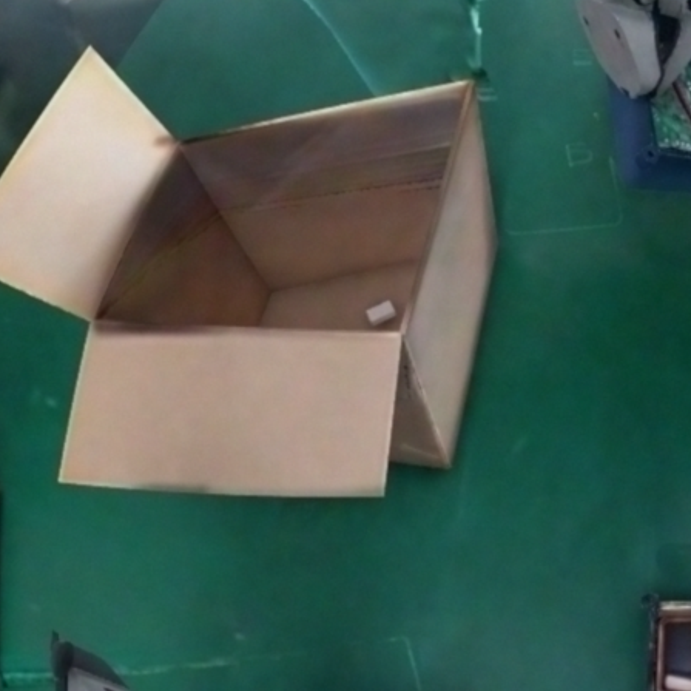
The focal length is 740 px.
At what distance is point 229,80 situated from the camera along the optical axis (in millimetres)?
614

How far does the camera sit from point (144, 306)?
355 millimetres

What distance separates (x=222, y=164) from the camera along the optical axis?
371mm

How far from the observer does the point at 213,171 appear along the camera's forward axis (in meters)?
0.375

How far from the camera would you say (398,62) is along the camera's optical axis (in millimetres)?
574

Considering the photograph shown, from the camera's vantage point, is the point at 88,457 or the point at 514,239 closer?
the point at 88,457

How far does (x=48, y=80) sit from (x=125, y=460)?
54.1 centimetres

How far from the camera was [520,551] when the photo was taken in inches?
14.55

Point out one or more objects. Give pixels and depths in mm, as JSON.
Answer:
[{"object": "open cardboard box", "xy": [195, 361], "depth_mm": 308}]

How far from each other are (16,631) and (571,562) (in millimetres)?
329

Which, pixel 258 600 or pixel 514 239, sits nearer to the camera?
pixel 258 600

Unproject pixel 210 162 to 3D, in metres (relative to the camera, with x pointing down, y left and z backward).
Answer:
(-0.092, 0.071, -0.369)

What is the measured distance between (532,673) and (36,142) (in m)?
0.349

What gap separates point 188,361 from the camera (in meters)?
0.308

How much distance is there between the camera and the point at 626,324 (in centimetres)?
41.3

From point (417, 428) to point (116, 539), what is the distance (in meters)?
0.202

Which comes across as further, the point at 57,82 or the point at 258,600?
the point at 57,82

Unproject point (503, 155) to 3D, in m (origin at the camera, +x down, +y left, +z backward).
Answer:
(-0.134, -0.112, -0.498)
